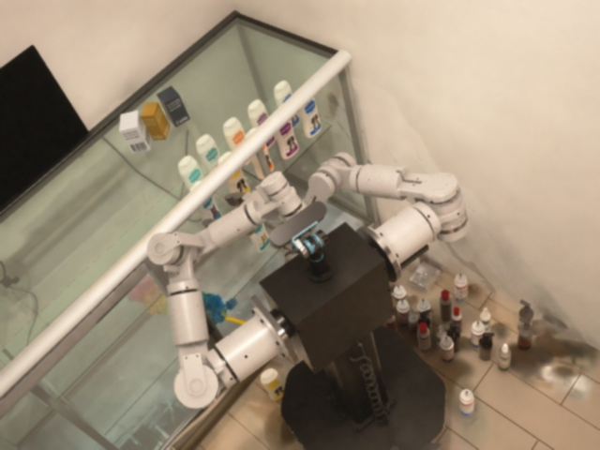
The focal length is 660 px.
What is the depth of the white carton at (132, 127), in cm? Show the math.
True size ≈ 13.7 cm
Edge pixels: (125, 113), (144, 152)
Apparent size = √((144 − 125)² + (152 − 113)²) = 43 px
Distance from the camera = focal length × true size ÷ apparent size = 660 × 13.7 ÷ 43 = 210.3 cm
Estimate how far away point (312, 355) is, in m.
1.730
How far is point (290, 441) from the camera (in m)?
2.542
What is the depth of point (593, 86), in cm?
165.8
